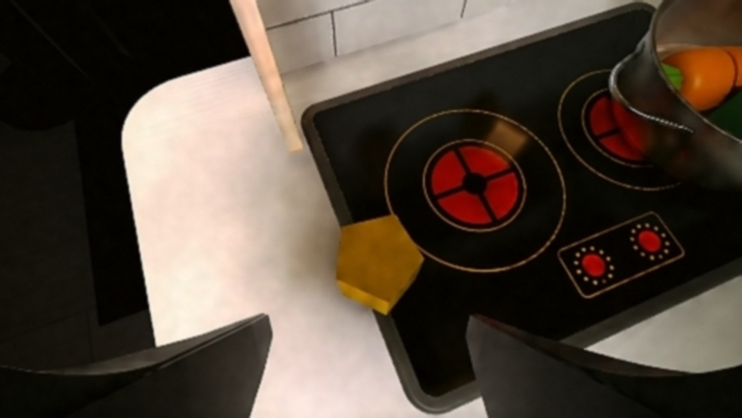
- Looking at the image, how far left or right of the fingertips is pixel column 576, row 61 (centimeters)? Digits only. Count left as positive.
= -14.3
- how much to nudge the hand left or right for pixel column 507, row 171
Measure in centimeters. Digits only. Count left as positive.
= -8.4
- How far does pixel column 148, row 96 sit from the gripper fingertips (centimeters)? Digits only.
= 22.9
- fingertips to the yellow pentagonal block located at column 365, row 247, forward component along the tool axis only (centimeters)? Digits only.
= 4.6
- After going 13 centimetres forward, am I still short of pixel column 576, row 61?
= yes
